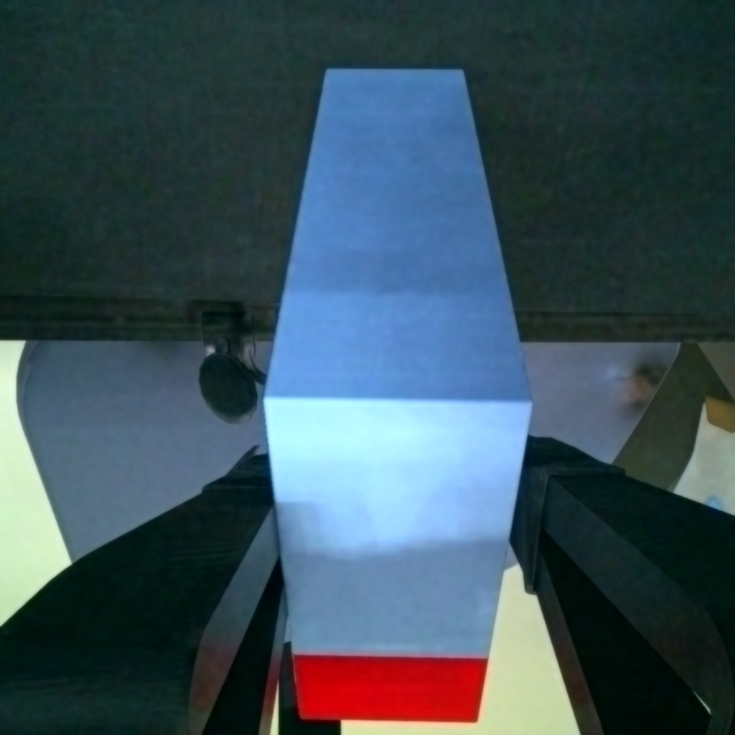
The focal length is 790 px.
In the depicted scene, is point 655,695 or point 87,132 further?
point 87,132

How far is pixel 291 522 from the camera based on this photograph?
0.365 ft

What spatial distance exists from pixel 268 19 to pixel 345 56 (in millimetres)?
26

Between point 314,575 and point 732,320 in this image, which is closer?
point 314,575

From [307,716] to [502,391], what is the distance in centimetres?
8.4

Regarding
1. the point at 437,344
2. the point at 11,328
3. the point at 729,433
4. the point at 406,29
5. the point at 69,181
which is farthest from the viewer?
the point at 729,433

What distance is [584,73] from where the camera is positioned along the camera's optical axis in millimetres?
259

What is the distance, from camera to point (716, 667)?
72 millimetres

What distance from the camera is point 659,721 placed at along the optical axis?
103 mm

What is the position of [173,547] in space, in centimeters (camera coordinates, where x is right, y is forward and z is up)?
(-2.3, 9.3, -2.1)

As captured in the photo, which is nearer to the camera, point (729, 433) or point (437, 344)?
point (437, 344)

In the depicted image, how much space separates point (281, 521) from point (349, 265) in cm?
4.0

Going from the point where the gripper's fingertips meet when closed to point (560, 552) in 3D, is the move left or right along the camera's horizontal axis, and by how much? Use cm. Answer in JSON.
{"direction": "right", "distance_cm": 2.4}

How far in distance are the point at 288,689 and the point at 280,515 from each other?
0.853 meters

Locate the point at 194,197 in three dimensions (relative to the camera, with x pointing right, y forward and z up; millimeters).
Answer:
(-61, 278, 60)

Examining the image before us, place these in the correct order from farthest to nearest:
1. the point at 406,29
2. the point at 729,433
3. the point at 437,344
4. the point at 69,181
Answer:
the point at 729,433
the point at 69,181
the point at 406,29
the point at 437,344

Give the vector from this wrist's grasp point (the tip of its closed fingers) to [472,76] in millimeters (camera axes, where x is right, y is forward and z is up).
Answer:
(28, 109, 110)

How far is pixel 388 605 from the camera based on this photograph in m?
0.123

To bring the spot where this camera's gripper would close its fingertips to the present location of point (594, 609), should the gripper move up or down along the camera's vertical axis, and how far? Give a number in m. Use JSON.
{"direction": "down", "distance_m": 0.021}

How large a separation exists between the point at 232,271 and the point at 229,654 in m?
0.228

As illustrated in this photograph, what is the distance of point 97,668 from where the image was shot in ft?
0.225

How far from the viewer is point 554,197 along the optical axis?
0.941ft

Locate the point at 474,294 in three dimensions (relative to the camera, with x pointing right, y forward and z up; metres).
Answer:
(0.015, 0.114, 0.011)

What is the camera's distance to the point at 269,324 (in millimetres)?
315

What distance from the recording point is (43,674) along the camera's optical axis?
68 millimetres

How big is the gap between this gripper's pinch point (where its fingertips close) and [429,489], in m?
0.042

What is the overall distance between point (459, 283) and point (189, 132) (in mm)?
177
